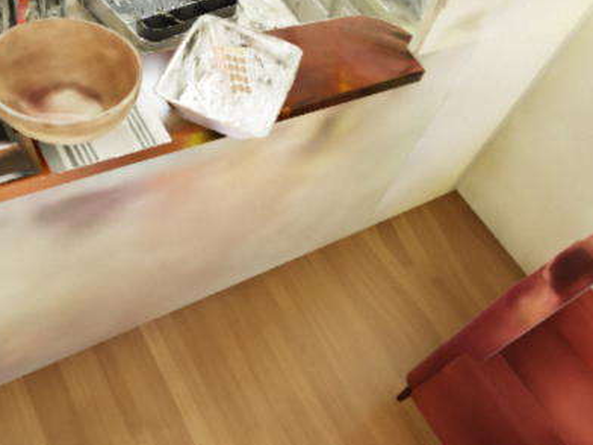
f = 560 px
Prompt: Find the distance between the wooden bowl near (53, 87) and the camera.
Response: 1.13 m or so.

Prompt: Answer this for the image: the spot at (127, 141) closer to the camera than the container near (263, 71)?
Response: yes

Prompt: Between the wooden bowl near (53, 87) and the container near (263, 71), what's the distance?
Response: Looks like 0.47 m.

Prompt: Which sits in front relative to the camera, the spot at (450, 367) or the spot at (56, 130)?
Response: The spot at (56, 130) is closer.

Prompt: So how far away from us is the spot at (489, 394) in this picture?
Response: 1.59 m from the camera.

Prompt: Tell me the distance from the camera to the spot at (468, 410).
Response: 1.70 m, roughly.

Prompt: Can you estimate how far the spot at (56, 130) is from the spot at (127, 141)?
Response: Best guess: 0.18 m.

